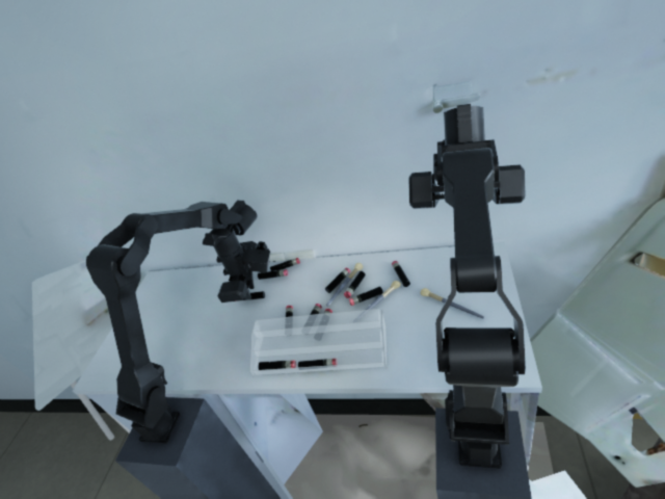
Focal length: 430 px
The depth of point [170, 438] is eighty-seven centimetres.
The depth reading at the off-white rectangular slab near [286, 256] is one hundred twenty centimetres.
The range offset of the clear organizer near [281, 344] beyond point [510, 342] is fifty-four centimetres.
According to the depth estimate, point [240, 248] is one hundred one centimetres from the camera.
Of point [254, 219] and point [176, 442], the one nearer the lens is point [176, 442].
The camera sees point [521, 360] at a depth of forty-two centimetres.
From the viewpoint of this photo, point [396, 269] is one hundred six centimetres away.
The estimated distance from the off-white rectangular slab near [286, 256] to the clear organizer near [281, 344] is thirty-one centimetres.
